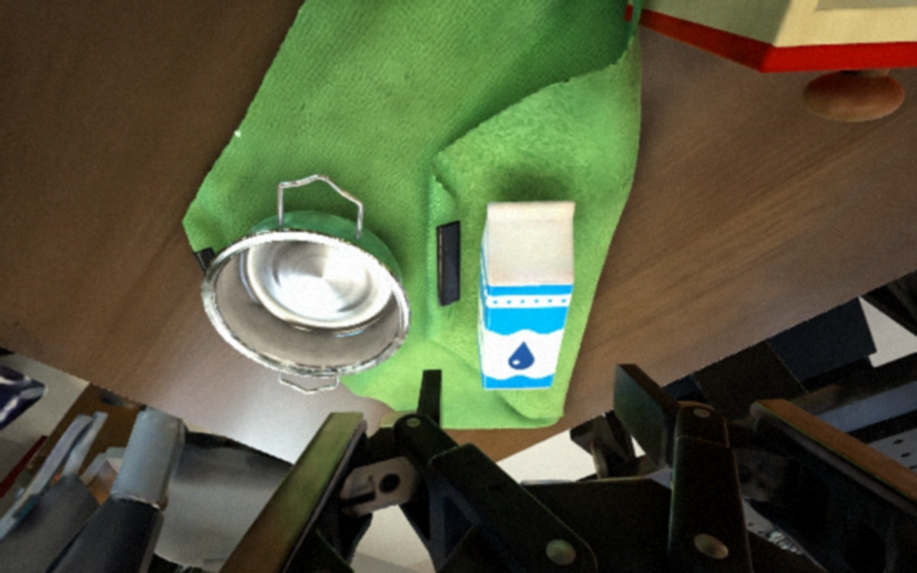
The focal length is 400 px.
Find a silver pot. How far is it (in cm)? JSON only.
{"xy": [308, 285], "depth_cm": 22.7}
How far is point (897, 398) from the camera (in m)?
0.266
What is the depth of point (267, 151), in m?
0.184
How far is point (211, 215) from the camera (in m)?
0.203
